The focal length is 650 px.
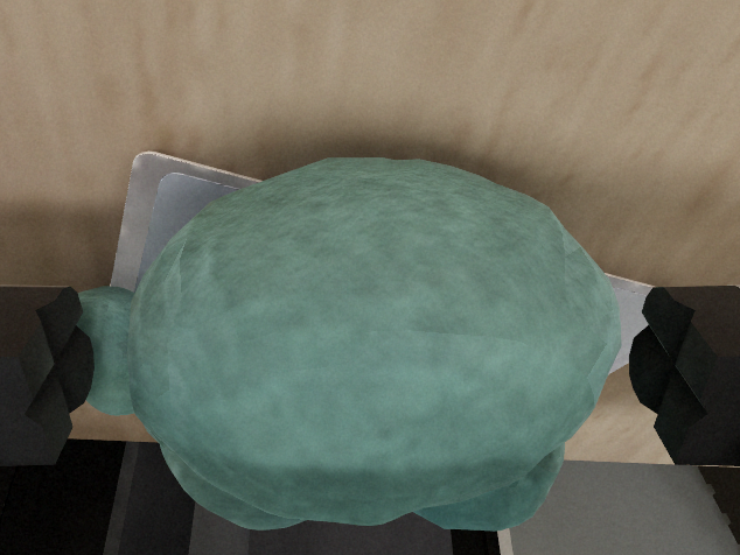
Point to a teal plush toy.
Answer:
(414,338)

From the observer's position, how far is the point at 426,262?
7.0 centimetres

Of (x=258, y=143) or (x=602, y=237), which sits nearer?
(x=258, y=143)

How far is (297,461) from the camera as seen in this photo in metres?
0.077

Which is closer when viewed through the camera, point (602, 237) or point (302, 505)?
point (302, 505)

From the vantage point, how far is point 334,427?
7.4cm

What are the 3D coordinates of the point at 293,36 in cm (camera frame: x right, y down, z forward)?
(-1.0, -3.1, 8.4)

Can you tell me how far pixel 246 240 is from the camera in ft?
0.245

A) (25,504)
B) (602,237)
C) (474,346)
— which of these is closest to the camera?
(474,346)

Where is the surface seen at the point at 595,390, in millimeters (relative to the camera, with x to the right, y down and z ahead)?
(28, 14, 82)

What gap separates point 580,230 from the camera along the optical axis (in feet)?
0.385

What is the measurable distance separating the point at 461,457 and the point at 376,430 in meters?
0.012

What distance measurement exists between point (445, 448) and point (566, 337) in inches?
0.75

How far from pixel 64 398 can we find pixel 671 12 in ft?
0.308

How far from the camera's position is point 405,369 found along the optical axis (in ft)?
0.231

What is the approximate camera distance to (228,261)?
0.074 m

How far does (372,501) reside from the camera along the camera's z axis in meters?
0.083

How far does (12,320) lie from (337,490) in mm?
44
